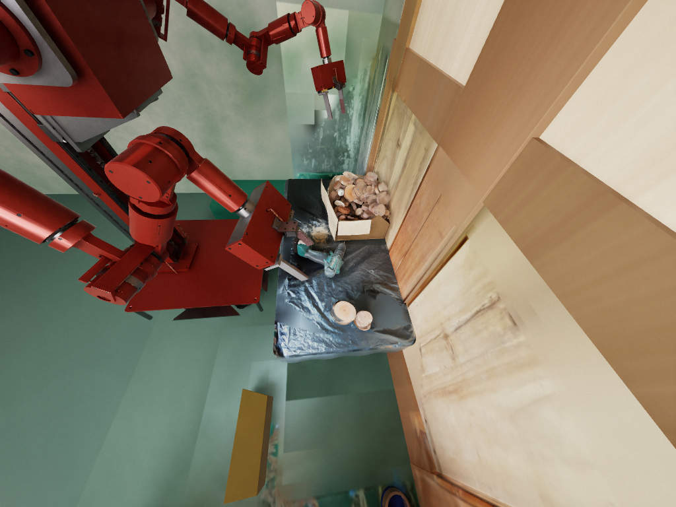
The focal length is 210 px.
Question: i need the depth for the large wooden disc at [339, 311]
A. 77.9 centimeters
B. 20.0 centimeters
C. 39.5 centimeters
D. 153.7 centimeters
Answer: A

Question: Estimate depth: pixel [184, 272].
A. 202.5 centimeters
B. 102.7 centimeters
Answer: B

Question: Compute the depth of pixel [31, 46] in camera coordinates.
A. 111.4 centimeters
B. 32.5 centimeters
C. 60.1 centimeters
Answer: B

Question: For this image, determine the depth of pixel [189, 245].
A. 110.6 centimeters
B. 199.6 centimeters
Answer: A

